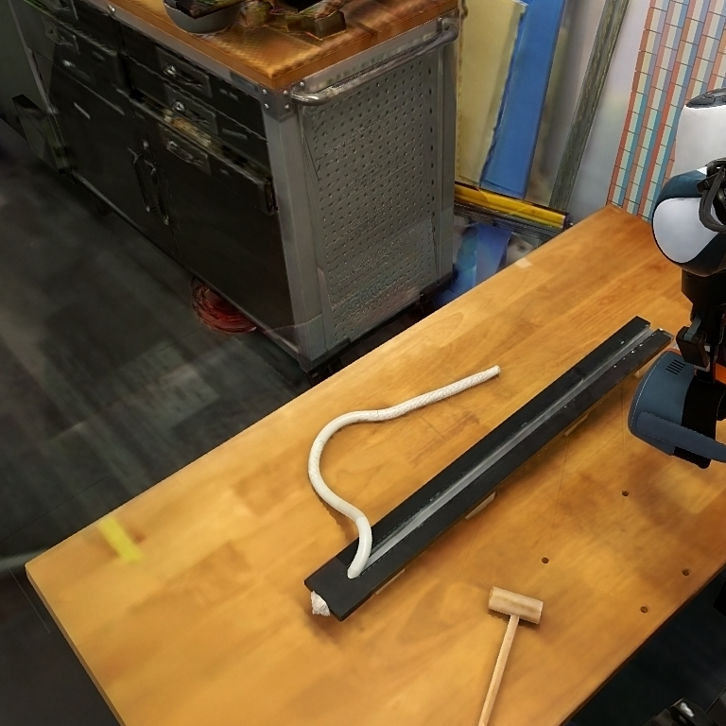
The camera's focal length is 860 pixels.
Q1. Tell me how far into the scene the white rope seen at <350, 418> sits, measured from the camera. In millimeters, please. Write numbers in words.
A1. one thousand two hundred eighty millimetres

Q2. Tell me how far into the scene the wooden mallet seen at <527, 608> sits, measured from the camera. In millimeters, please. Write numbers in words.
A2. one thousand thirty-three millimetres

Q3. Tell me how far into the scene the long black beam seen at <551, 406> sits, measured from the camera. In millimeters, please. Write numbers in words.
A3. one thousand two hundred twenty-five millimetres

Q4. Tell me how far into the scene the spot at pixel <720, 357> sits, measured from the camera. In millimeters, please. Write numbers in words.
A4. one thousand sixty-three millimetres

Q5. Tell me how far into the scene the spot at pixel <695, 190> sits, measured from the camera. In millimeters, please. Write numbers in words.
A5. seven hundred seventy-nine millimetres

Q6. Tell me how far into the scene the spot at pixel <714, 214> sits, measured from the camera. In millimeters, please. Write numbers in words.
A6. seven hundred sixty-five millimetres

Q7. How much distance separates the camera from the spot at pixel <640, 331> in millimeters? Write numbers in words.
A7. one thousand three hundred fifteen millimetres

